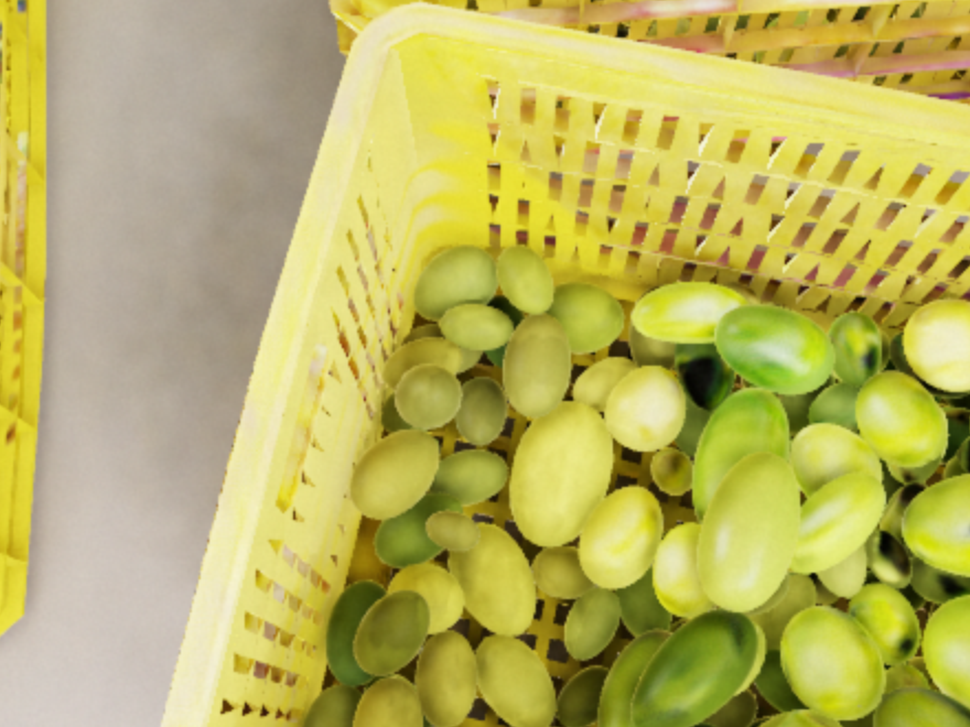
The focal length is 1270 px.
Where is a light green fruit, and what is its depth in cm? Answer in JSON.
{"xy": [759, 554], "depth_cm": 58.2}
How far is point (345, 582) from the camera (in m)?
0.71
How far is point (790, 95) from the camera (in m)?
0.51
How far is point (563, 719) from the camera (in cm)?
65.7
